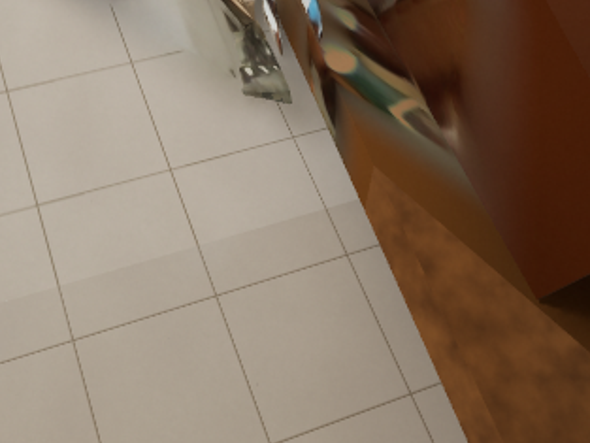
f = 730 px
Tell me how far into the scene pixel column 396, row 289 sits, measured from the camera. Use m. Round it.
Estimated at 1.4 metres.
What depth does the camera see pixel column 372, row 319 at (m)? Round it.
I'd estimate 1.4 metres.
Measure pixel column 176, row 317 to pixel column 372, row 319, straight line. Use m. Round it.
0.4 metres
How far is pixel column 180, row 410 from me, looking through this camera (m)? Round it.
The camera is 1.3 metres from pixel column 180, row 410.
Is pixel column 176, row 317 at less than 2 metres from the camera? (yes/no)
yes
